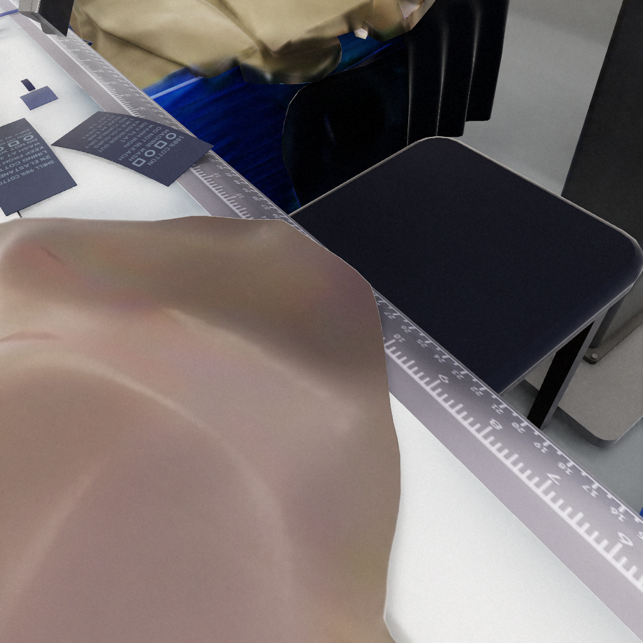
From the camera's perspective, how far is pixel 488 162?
2.337 ft

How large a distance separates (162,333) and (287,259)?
0.069 metres

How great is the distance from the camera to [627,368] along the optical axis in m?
0.952

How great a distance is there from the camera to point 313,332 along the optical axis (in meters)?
0.208

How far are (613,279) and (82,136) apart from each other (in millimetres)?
533

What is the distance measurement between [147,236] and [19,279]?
5.8 centimetres

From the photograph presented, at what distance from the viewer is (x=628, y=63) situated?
2.095 ft

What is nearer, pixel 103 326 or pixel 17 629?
pixel 17 629

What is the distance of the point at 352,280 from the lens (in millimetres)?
223

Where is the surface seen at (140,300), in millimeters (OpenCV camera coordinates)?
(-73, -8, 209)

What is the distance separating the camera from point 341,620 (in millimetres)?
133

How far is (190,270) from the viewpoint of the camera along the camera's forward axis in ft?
0.754

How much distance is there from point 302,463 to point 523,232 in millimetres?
548

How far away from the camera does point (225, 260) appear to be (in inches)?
9.33

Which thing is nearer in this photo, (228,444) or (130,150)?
(228,444)

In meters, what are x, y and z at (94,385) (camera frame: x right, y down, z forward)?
(-0.070, 0.020, 0.160)

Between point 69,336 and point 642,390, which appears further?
point 642,390
